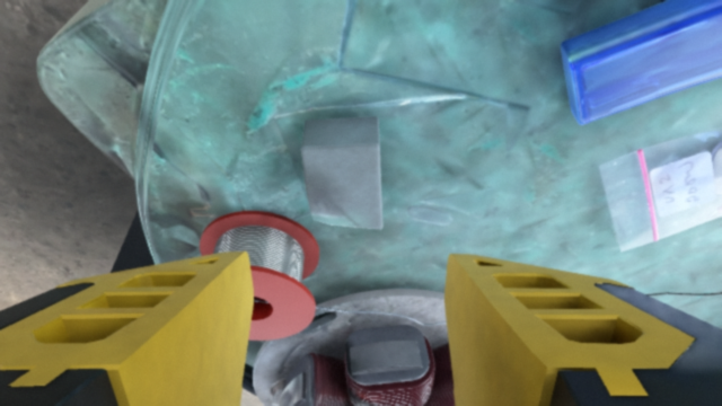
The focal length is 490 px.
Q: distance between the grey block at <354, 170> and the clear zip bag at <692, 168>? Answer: 10.9 centimeters
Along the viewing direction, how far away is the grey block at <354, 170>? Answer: 14.1 centimeters
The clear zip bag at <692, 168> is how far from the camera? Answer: 15.6 centimeters
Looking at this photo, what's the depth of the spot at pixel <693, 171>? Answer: 15.7 centimeters
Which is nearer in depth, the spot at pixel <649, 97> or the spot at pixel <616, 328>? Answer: the spot at pixel <616, 328>
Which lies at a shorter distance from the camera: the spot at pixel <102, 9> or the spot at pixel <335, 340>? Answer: the spot at pixel <102, 9>
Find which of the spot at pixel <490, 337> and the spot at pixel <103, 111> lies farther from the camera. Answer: the spot at pixel <103, 111>
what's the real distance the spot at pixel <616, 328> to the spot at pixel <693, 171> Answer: 12.1 centimeters
